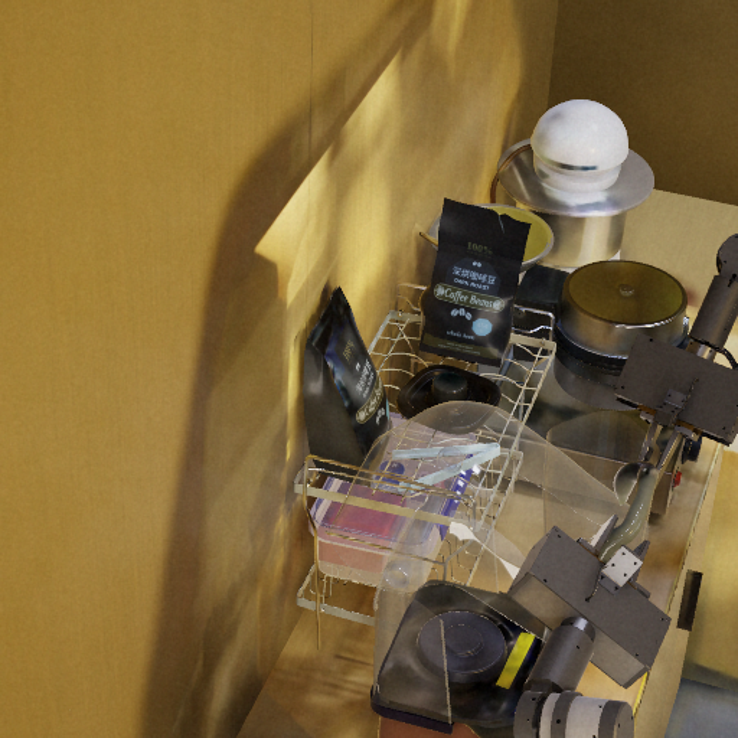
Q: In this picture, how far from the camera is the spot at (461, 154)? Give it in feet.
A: 9.6
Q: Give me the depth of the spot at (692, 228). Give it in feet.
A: 11.3
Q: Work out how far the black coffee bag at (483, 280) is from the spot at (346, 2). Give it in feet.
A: 1.7
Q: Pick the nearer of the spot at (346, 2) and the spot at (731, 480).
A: spot at (346, 2)
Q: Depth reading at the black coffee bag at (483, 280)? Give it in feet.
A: 8.4
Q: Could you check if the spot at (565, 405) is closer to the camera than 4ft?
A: no
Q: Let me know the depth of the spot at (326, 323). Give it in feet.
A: 7.6
